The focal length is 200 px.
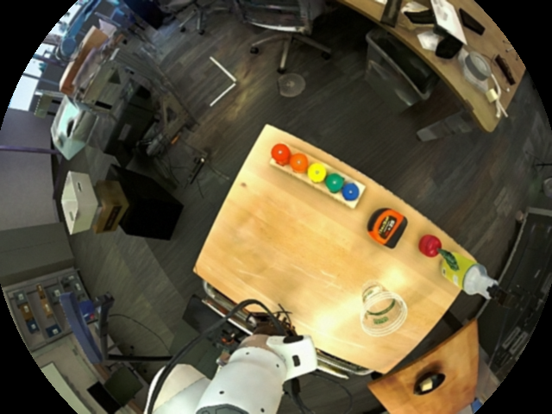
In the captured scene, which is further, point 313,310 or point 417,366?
point 417,366

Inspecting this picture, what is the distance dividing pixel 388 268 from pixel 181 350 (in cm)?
44.7

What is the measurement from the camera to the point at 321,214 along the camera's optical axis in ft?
1.421

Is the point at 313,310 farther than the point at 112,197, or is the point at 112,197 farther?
the point at 112,197

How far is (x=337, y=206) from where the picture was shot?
1.391 ft

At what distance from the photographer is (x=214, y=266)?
50.2 cm

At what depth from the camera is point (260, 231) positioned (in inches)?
18.36

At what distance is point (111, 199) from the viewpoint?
901mm

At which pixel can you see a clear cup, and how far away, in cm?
(390,316), 32.0 cm

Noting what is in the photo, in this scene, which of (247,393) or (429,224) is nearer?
(247,393)

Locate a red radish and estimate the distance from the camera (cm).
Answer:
(429, 241), 33.8 cm

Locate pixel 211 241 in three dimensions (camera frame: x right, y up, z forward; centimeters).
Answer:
(-17.0, -9.0, 49.8)

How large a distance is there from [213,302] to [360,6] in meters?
1.372

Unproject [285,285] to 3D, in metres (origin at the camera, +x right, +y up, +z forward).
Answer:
(0.024, -0.192, 0.461)

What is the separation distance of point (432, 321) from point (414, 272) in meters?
0.198

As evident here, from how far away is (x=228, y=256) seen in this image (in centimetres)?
49.0

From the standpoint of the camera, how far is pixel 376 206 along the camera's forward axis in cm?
40.4

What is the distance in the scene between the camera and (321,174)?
0.386m

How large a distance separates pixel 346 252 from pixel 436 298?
32.0 cm
